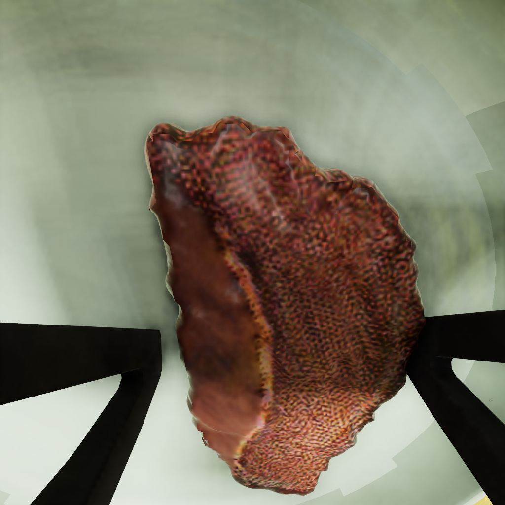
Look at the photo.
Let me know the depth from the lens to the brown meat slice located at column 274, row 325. I'd say 7.0 centimetres.
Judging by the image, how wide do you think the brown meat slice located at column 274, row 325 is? Something like 6.1 centimetres.
